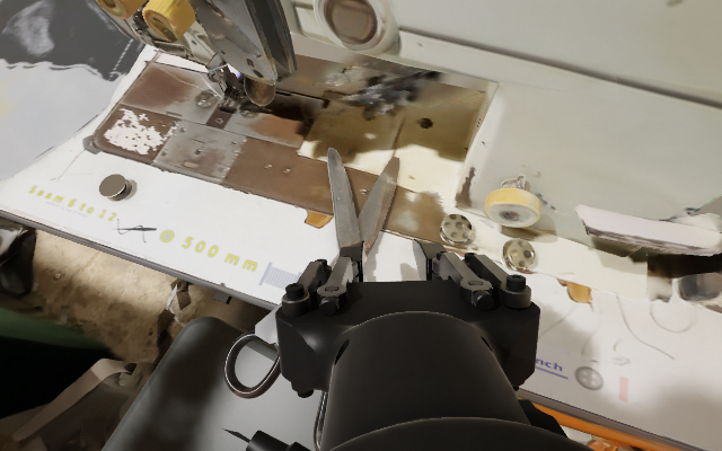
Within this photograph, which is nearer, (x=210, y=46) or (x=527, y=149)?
(x=527, y=149)

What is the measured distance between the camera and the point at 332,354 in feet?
0.341

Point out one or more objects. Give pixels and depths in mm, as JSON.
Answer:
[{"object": "yellow rimmed wheel", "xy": [519, 204], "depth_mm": 227}, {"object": "sewing machine lever", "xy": [616, 227], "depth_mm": 201}, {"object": "dark grey scissors", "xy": [351, 235], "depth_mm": 282}]

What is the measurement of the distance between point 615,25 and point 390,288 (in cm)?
14.3

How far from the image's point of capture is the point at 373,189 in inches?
12.01

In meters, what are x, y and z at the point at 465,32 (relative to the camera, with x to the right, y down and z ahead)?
(0.051, -0.095, 0.171)

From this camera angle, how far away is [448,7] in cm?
16.4

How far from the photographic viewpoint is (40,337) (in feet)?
2.807

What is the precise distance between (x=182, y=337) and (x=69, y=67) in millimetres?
581

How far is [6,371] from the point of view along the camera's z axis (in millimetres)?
748

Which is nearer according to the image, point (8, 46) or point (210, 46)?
point (210, 46)

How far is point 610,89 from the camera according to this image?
0.551ft

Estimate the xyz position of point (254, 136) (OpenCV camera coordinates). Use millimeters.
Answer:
(-105, -87, 344)

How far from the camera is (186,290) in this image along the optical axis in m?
1.084

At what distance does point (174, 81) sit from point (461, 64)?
33.4 cm

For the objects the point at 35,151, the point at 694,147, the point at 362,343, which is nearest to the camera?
the point at 362,343

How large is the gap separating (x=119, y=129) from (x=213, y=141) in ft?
0.349

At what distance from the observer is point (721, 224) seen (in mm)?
208
